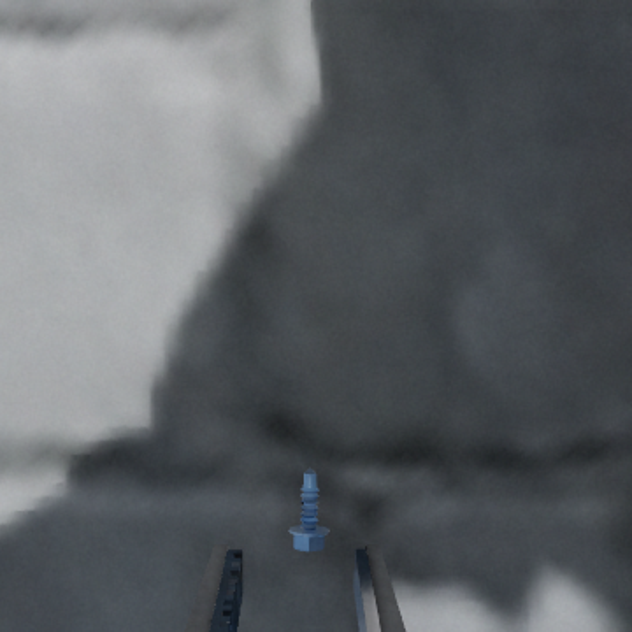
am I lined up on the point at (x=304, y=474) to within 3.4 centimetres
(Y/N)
Y
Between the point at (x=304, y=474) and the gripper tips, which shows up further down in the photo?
the gripper tips
